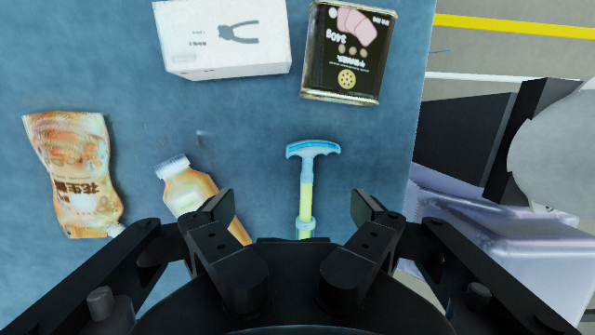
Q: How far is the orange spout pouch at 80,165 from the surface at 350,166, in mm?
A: 365 mm
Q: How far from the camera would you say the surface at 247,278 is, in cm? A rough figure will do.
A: 5 cm
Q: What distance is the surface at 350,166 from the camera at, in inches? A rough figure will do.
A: 11 in
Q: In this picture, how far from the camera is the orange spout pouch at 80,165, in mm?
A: 259 mm
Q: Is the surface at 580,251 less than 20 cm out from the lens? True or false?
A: false
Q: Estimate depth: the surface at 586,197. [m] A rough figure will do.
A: 0.22 m
